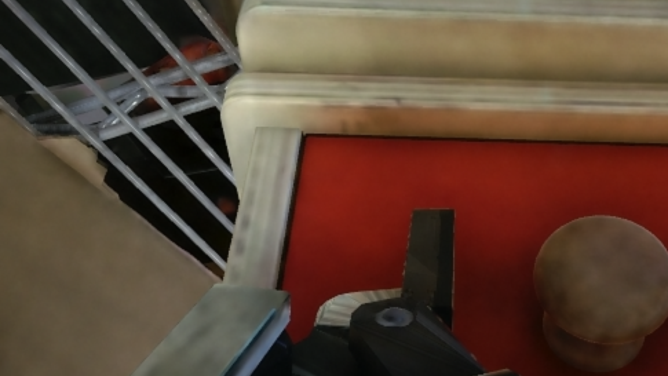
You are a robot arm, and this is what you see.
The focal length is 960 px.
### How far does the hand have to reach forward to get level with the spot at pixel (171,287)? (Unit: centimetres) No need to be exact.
23

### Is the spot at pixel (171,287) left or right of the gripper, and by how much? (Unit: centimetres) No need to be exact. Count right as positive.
-16

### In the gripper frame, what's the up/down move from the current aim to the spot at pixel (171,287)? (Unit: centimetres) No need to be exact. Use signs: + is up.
-13

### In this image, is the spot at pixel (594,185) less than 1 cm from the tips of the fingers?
no

